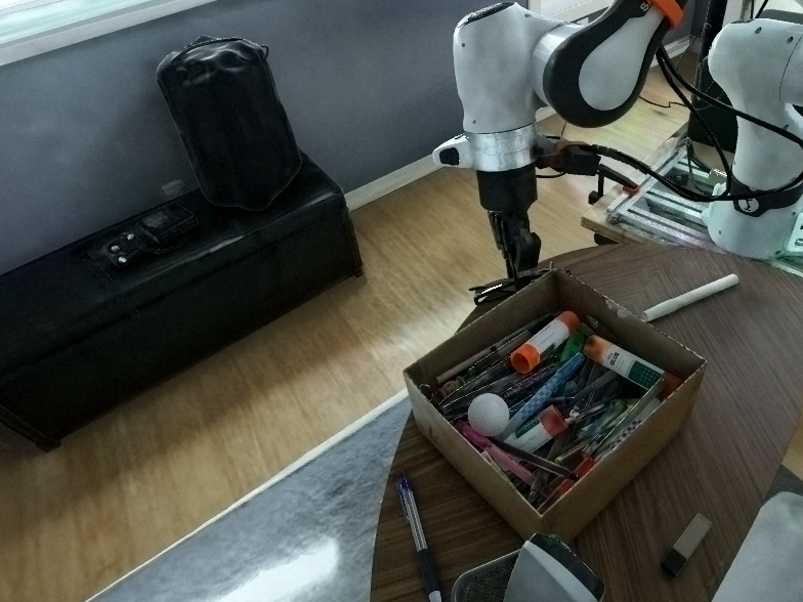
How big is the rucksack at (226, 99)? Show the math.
Actual span ≈ 55.1 cm
Endpoints: (200, 36), (269, 203)
Span in the image = √((269 − 200)² + (203 − 36)²) = 181 px
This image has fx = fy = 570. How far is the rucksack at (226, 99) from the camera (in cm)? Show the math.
Depth = focal length × actual span / span in the image = 570 × 55.1 / 181 = 173.5 cm
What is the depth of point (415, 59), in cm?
237.3
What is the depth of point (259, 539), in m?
1.067
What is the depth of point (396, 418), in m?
1.250
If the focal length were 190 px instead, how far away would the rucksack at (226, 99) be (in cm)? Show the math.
Depth = focal length × actual span / span in the image = 190 × 55.1 / 181 = 57.8 cm
